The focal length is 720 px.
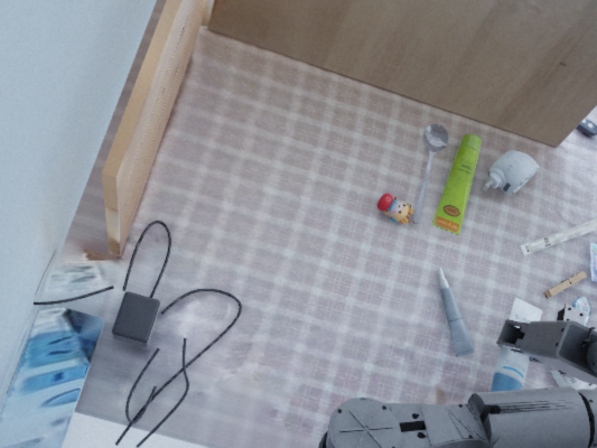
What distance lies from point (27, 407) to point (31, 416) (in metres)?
0.011

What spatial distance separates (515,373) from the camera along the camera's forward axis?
3.040ft

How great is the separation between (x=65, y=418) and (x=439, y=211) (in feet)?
1.856

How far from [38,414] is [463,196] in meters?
0.630

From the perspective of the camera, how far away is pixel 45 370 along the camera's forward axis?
837 millimetres

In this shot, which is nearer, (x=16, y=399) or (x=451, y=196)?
(x=16, y=399)

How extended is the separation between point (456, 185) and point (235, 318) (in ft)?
1.232

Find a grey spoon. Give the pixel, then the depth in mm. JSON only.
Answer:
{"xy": [437, 140], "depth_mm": 1077}

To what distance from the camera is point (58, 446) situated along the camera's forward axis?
0.817m

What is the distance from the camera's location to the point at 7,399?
32.28 inches

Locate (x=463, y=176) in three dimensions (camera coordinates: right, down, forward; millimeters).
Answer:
(240, -69, 1047)

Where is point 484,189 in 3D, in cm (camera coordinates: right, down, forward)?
(27.2, -5.0, 105.0)

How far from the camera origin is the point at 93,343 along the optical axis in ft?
2.816

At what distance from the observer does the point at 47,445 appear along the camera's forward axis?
81.3cm

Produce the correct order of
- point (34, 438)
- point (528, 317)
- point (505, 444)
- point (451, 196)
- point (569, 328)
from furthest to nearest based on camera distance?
point (451, 196) → point (528, 317) → point (34, 438) → point (569, 328) → point (505, 444)

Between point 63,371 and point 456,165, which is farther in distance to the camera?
point 456,165

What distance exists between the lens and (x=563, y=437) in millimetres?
580

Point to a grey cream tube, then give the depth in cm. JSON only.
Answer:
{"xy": [462, 337], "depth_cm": 98.4}

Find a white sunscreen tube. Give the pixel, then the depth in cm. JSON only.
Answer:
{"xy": [518, 366], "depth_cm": 93.2}

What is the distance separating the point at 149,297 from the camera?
2.879ft

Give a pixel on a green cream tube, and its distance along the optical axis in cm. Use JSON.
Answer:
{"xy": [456, 192], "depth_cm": 104.3}
